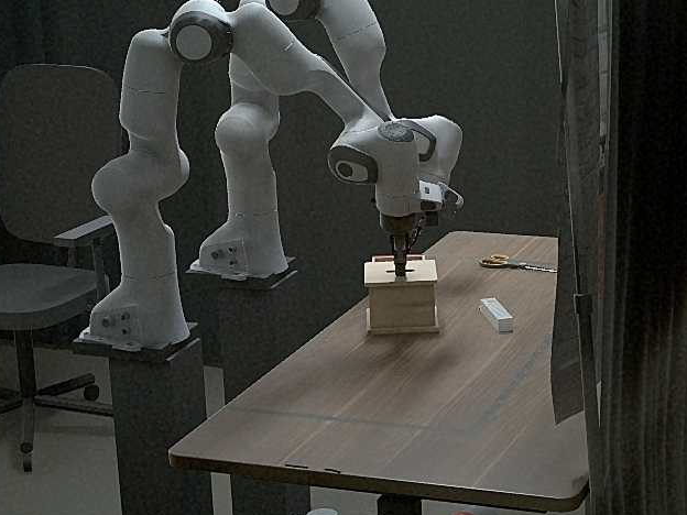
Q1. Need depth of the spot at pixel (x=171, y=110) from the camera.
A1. That's 3.48 m.

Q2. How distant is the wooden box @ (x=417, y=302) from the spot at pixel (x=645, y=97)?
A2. 0.84 m or so.

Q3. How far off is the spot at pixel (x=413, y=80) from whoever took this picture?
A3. The camera is 5.53 m from the spot at pixel (x=413, y=80).

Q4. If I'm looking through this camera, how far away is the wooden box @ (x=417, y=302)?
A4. Maybe 3.65 m.

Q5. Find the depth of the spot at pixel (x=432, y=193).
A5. Looks like 3.54 m.

